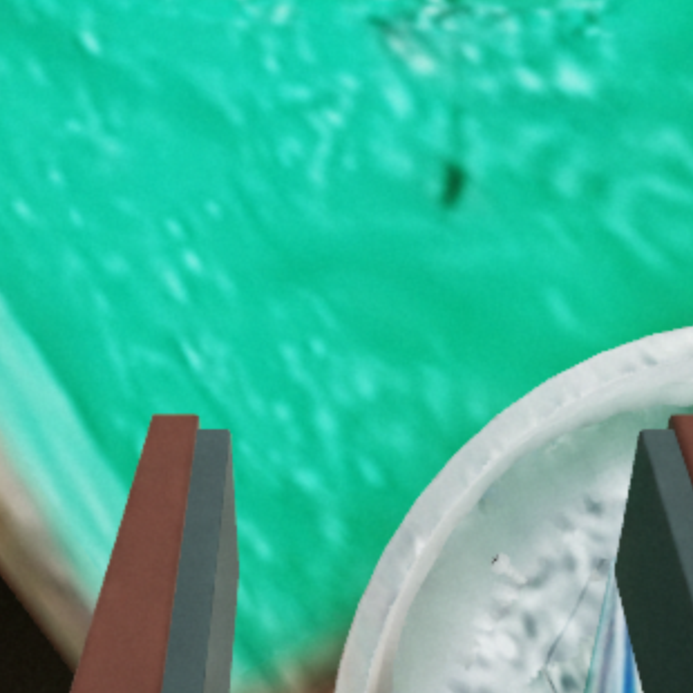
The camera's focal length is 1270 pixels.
How far is the spot at (x=555, y=461) from where the picture was taken? In inches, please. Return JSON.
=> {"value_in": 9.4}
From where this photo was taken, how far away is the spot at (x=562, y=466)? In inches, please. Return JSON.
=> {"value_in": 9.4}
Measure the spot at (x=179, y=653) to the spot at (x=577, y=620), straight line. In inches, please. Return JSON.
=> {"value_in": 6.1}
Is the spot at (x=577, y=620) nearer than 21 in to the camera or not? Return JSON.
=> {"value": true}
I'd like the distance from the camera to the spot at (x=566, y=468). In inches, please. Return JSON.
=> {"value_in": 9.5}
In three-dimensional space, how far apart are the spot at (x=566, y=468) and the spot at (x=510, y=548)? In inches, please. Return JSON.
=> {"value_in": 0.7}
Am I right that the spot at (x=423, y=689) is closer to the camera than the spot at (x=179, y=653), or not? Return JSON.
=> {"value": false}
